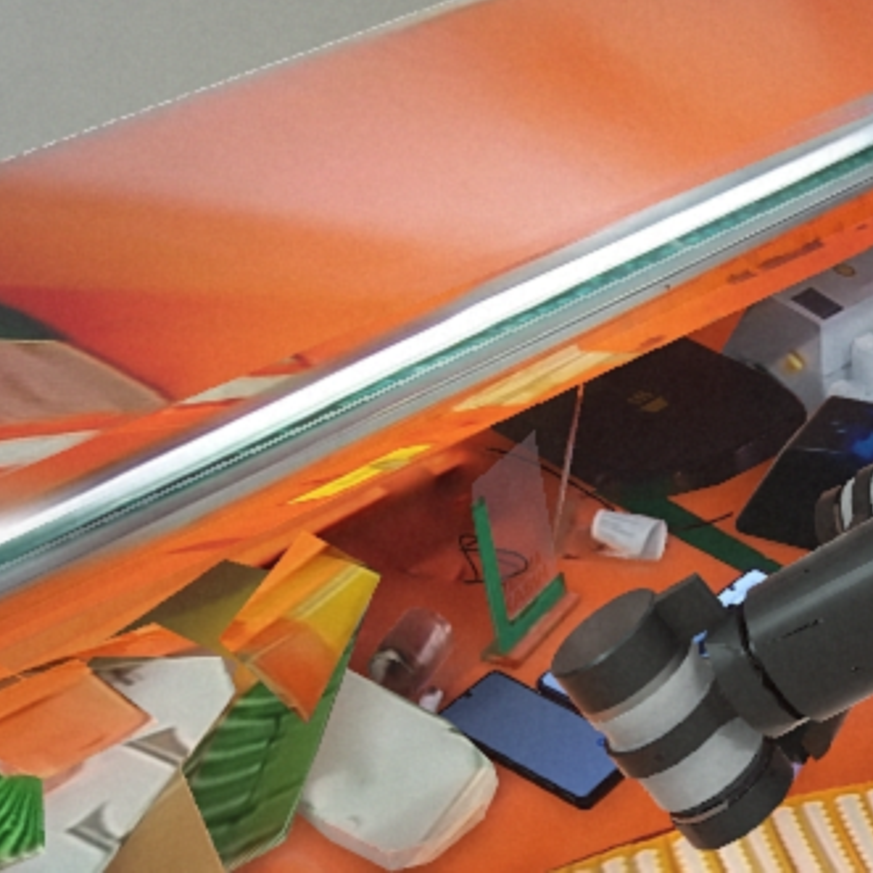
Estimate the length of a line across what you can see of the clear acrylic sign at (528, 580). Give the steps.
True size: about 19.0 cm
Edge pixels: (521, 443), (532, 655)
Size in pixels = sqrt((532 - 521)^2 + (655 - 443)^2) = 212 px
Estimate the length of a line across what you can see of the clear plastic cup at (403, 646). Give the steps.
True size: about 5.3 cm
Edge pixels: (386, 633), (436, 672)
Size in pixels = sqrt((436 - 386)^2 + (672 - 633)^2) = 63 px
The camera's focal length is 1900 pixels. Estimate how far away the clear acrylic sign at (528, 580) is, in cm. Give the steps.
Distance from the camera = focal length * true size / size in pixels = 1900 * 19.0 / 212 = 170.3 cm
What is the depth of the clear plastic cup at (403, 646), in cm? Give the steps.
Distance from the camera = focal length * true size / size in pixels = 1900 * 5.3 / 63 = 159.8 cm
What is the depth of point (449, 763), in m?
1.496
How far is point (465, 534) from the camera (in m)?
1.808
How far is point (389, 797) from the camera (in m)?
1.478
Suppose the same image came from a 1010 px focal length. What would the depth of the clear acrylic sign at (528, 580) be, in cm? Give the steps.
Distance from the camera = focal length * true size / size in pixels = 1010 * 19.0 / 212 = 90.5 cm
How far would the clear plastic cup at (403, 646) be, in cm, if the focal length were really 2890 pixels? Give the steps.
Distance from the camera = focal length * true size / size in pixels = 2890 * 5.3 / 63 = 243.1 cm
